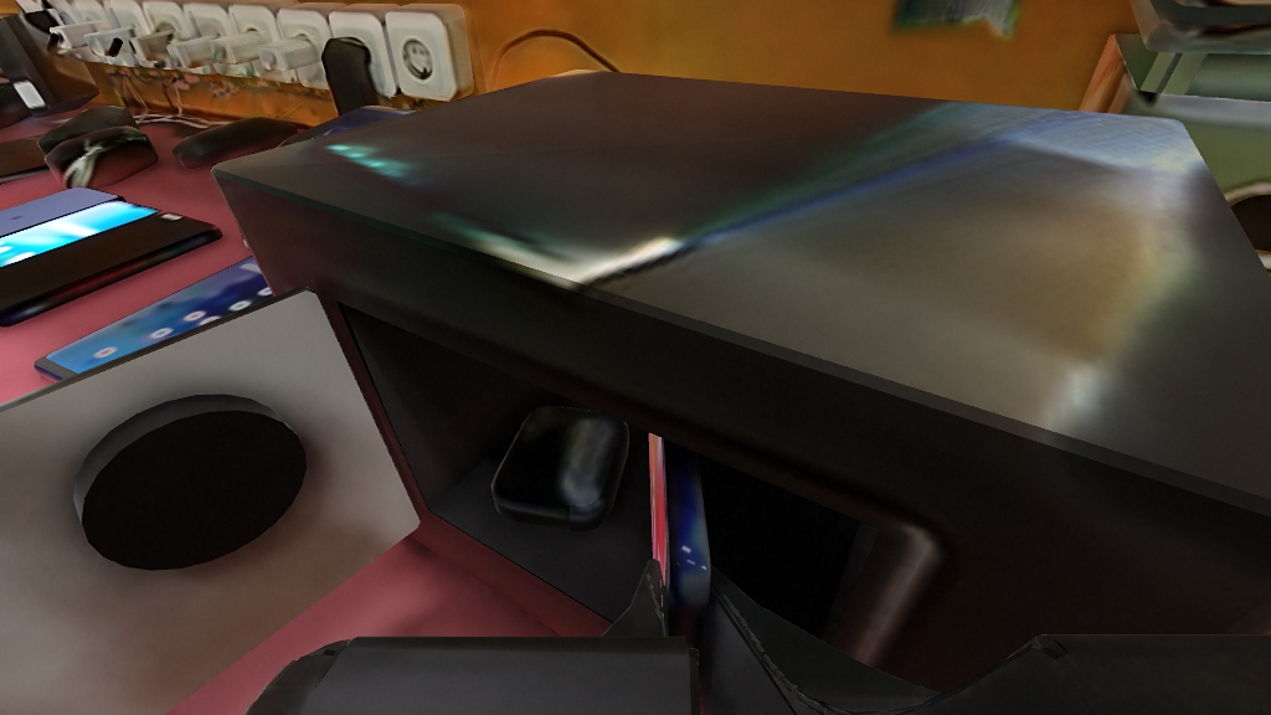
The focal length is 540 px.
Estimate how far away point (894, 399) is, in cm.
6.9
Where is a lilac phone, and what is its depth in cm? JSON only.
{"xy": [73, 195], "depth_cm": 53.6}
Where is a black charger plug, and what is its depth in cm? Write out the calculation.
Location: (346, 73)
Edges: (327, 83), (378, 67)
Size in pixels = √((378 - 327)² + (83 - 67)²) = 53 px
Actual size ≈ 5.8 cm
Distance from the camera = focal length · actual size / size in pixels = 540 · 5.8 / 53 = 59.1 cm
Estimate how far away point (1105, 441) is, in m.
0.061
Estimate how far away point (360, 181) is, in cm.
12.9
